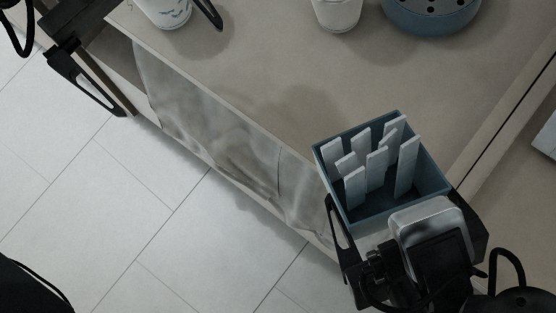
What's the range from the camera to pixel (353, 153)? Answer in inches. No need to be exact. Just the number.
18
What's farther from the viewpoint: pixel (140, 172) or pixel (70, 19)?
pixel (140, 172)
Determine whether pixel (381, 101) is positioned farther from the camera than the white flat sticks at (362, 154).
yep
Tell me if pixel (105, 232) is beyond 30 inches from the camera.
yep
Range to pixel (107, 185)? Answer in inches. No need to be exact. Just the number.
66
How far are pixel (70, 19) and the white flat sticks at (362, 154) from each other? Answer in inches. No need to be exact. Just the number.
10
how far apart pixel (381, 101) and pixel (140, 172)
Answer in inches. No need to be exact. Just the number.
43
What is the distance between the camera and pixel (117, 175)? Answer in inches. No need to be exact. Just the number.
66
